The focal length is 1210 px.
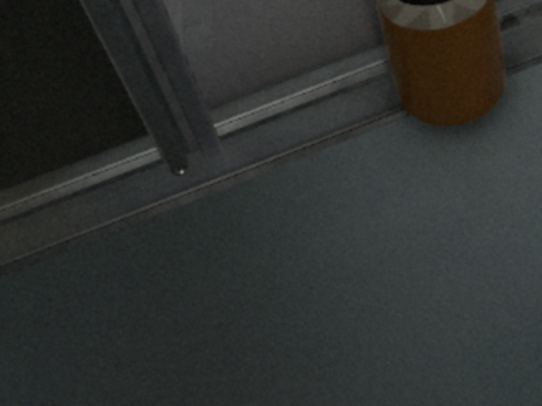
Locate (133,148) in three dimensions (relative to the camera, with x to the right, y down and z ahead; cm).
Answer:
(-7.0, -2.8, 62.9)

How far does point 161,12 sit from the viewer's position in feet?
1.657

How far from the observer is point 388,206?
1.917 feet

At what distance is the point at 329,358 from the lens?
55.7 cm

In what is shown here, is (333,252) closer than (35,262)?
Yes

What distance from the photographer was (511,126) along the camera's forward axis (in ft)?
1.942

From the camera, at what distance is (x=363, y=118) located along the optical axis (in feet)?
2.018

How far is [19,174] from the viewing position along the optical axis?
4.974 feet

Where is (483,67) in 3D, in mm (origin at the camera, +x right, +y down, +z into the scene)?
(100, -64, 566)

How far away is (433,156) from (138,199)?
0.149 meters

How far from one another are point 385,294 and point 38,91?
107.1 cm

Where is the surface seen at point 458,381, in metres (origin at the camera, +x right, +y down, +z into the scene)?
(0.084, 0.080, 0.543)

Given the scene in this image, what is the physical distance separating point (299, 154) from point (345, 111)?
32 mm

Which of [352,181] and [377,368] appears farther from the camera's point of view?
[352,181]

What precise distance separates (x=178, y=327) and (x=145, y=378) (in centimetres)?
2.8

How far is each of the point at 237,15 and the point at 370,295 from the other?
150 millimetres

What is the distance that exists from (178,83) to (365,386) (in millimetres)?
161

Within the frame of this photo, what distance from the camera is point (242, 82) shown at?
2.109ft

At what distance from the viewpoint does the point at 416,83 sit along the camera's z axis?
57.3 cm

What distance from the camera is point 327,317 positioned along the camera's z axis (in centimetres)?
56.6
